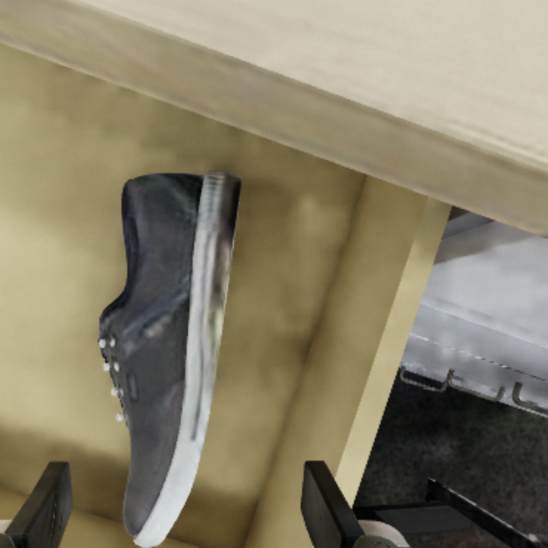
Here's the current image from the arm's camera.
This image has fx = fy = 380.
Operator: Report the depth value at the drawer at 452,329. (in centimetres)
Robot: 41.6cm from the camera.
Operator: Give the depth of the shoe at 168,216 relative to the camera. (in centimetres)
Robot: Estimated at 22.9cm.
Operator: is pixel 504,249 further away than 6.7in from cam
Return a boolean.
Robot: true
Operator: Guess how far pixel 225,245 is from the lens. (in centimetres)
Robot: The camera is 21.9cm from pixel 225,245.
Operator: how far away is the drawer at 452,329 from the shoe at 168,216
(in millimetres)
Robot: Somewhere around 314mm.
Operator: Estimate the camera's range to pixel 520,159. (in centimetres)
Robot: Approximately 15.3cm.
